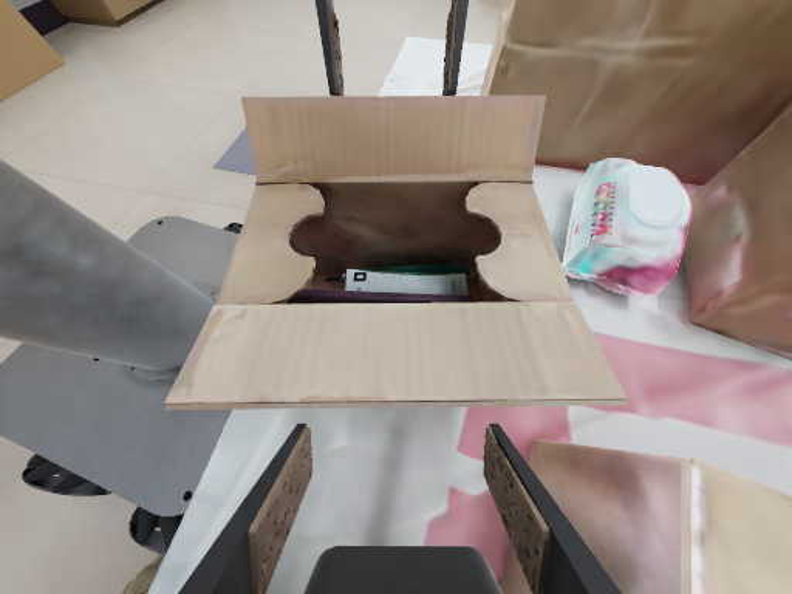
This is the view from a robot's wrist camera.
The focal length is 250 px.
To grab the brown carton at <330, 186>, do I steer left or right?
Left.
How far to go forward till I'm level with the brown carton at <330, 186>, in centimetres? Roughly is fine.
I'd say 10 centimetres.
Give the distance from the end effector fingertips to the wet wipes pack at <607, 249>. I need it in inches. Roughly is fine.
I estimate 12 inches.
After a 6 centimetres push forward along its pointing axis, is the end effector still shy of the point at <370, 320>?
Nope
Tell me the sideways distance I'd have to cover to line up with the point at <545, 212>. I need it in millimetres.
Maybe 217 millimetres right.
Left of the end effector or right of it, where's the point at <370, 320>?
Left, I think.
